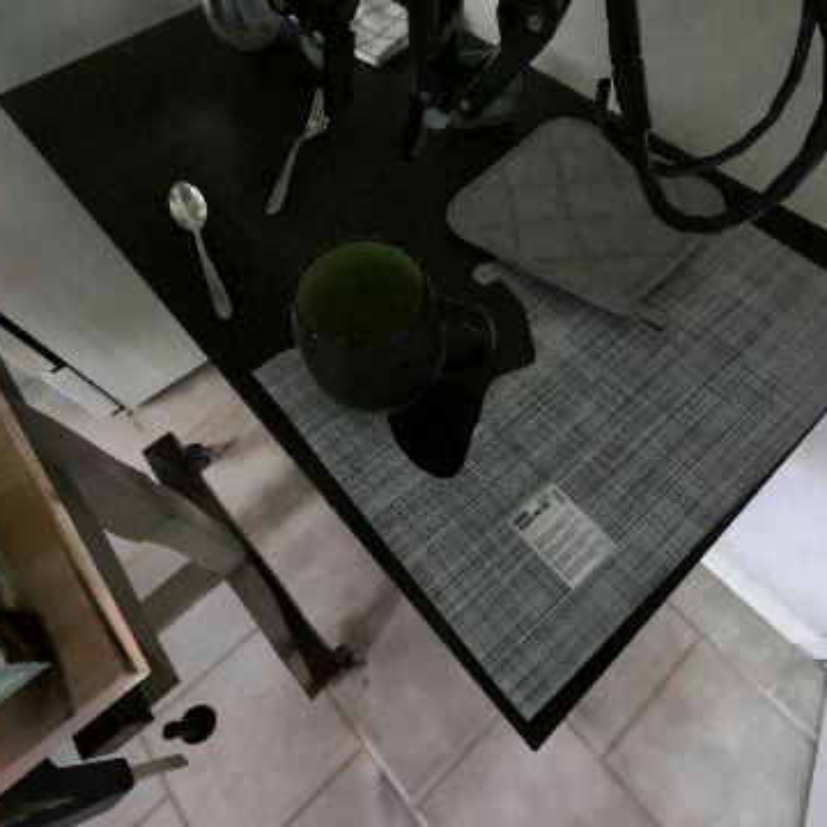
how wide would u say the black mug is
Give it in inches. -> 3.8
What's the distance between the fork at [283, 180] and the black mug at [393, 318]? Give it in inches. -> 8.9
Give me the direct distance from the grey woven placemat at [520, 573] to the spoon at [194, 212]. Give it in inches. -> 18.3
